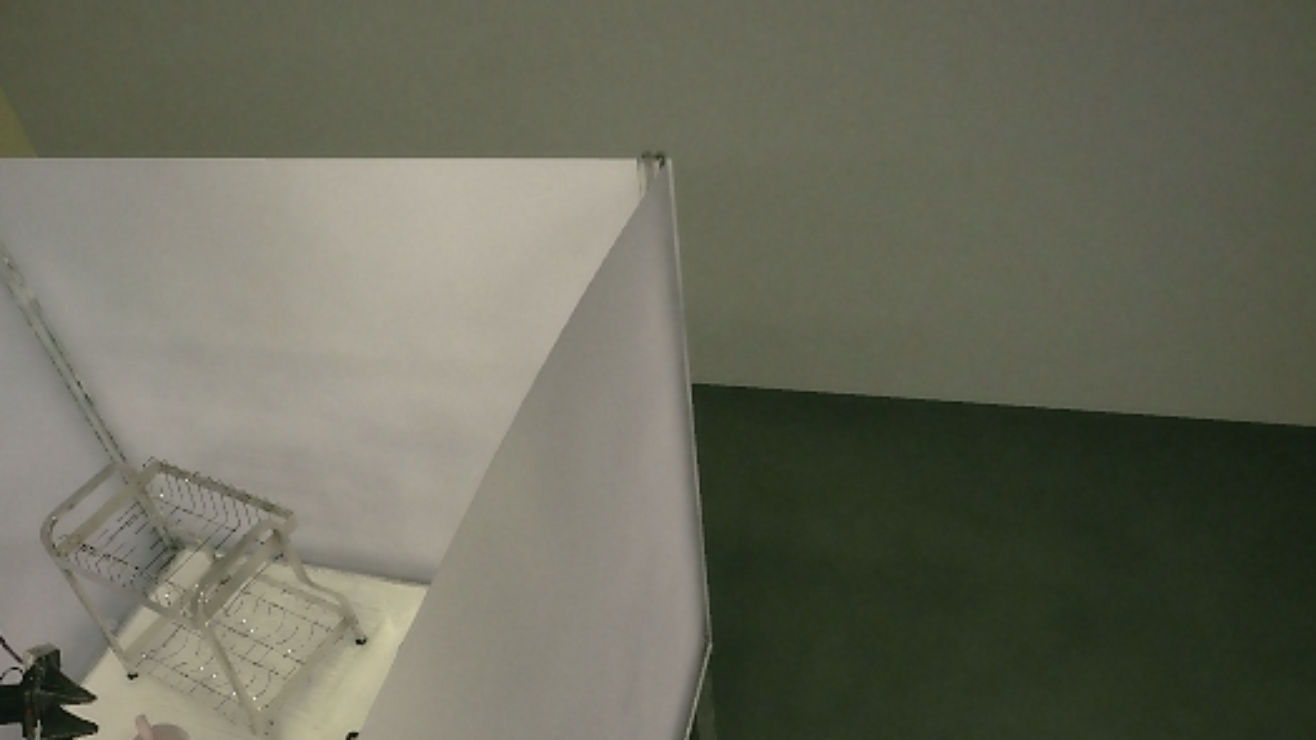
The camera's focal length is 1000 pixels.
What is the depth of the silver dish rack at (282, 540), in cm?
176.9
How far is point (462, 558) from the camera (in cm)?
80.2
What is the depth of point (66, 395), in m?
1.98
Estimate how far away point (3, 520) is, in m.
1.87
